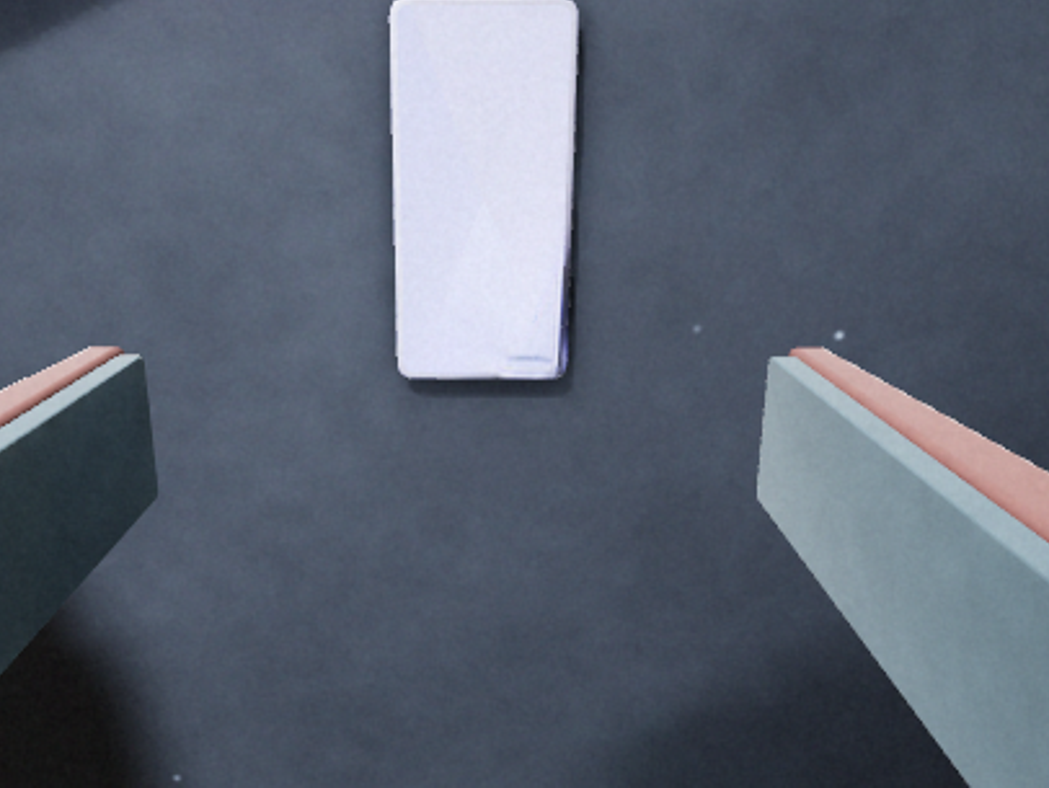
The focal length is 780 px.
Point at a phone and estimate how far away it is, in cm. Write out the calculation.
Pixel: (476, 96)
Opposite edges: (392, 188), (572, 188)
Size in the image = 572 - 392 = 180 px
Actual size ≈ 7.2 cm
Distance = focal length · actual size / size in the image = 780 · 7.2 / 180 = 31.2 cm
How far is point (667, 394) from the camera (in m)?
0.34
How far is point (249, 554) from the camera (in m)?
0.36
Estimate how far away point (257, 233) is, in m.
0.33
